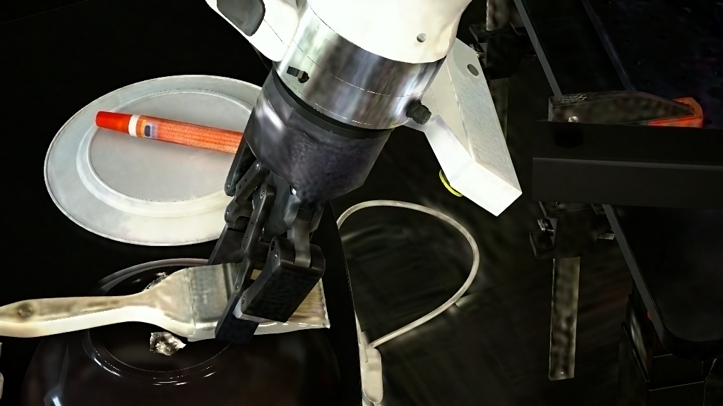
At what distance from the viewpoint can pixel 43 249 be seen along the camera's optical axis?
1304mm

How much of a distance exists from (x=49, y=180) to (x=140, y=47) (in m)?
0.168

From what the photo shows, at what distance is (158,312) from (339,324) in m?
0.148

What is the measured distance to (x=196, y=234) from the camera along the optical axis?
4.277 feet

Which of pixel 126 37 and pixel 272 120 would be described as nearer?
pixel 272 120

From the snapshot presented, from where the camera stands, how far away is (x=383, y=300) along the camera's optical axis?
2291mm

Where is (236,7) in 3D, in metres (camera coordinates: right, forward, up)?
(-0.067, 1.038, 0.106)

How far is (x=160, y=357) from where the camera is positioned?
44.74 inches

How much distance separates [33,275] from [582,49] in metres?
0.423

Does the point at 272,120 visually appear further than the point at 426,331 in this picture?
No

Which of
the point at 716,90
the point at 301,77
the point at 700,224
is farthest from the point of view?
the point at 716,90

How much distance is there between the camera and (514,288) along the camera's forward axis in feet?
7.538

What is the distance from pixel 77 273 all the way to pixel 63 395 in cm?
16.1

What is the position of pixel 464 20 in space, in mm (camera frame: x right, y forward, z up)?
(145, 2719, 258)

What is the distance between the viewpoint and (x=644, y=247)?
1.225 meters

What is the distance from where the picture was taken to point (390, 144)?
2515mm

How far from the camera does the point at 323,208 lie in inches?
42.04
